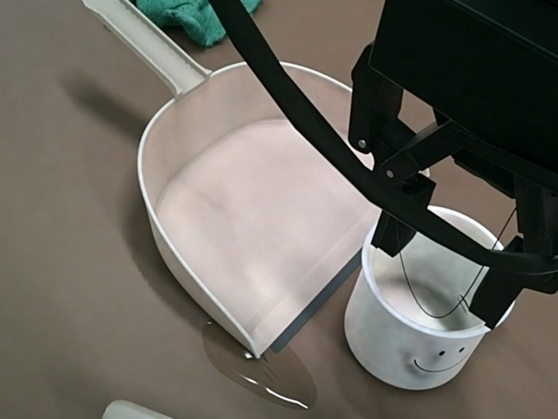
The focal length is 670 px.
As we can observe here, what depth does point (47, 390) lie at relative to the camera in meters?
0.420

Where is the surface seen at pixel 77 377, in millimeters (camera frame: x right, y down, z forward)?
(-127, 106, 427)

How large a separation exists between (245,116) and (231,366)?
0.736ft

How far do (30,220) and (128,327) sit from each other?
11.7 cm

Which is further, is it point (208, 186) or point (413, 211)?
point (208, 186)

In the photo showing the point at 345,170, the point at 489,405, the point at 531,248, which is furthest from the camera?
the point at 489,405

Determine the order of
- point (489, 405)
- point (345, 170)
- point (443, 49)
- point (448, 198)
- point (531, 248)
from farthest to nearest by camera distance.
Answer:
point (448, 198), point (489, 405), point (531, 248), point (443, 49), point (345, 170)

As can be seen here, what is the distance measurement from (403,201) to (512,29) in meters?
0.066

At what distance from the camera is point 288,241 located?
50.9 centimetres

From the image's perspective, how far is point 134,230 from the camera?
502 millimetres

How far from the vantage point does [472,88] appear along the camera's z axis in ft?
0.646

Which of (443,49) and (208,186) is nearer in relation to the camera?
(443,49)

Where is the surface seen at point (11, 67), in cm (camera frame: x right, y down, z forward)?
(-23.6, -12.6, 59.7)

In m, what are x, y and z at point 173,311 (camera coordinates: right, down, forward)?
(-0.073, 0.070, 0.463)

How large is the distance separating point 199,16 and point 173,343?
0.329 meters

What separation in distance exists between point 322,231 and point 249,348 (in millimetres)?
117

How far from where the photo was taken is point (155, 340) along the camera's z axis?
449mm

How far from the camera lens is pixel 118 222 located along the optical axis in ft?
1.657

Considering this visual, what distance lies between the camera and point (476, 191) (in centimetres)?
56.5

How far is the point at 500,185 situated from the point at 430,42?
9.9 cm

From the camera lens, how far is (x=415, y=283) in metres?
0.495

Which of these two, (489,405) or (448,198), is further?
(448,198)

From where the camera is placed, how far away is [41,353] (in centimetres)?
43.4
